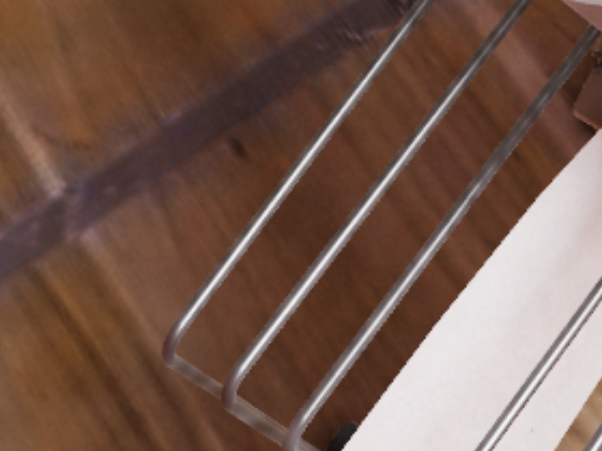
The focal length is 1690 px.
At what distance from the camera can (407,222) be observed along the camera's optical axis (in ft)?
2.050

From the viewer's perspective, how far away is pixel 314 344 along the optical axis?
61.8 cm

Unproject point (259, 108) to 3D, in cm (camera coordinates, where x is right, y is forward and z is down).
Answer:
(-1.6, 65.1, -4.5)

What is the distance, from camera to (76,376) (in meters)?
0.633

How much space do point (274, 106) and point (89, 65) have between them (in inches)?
3.06

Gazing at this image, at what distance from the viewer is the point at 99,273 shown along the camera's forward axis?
0.644 metres

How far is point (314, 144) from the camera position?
0.412 m

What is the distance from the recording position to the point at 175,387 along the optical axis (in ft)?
2.047

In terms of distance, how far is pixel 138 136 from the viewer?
0.658 metres

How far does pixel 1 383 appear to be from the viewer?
25.13 inches

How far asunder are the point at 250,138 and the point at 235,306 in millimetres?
66

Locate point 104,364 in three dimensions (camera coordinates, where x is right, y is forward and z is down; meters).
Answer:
(-0.072, 0.632, 0.051)
